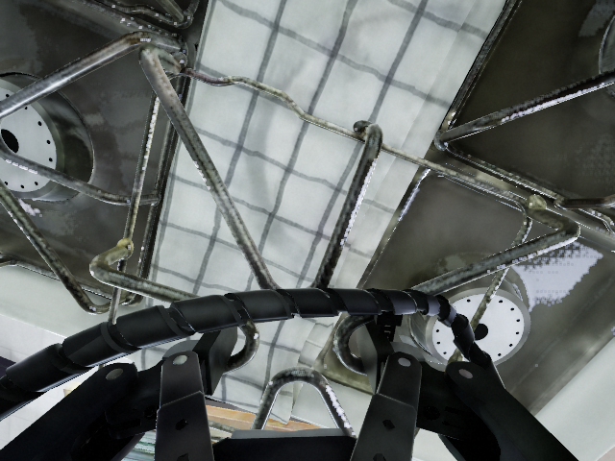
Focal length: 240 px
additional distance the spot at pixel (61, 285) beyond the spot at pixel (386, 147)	9.1 centimeters.
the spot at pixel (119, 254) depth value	13.0 centimeters.
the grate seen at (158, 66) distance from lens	9.3 centimeters.
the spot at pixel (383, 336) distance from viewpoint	10.4 centimeters.
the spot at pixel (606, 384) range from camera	21.4 centimeters.
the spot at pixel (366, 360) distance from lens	11.1 centimeters.
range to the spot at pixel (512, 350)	20.7 centimeters.
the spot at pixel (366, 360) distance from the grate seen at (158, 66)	15.1 centimeters.
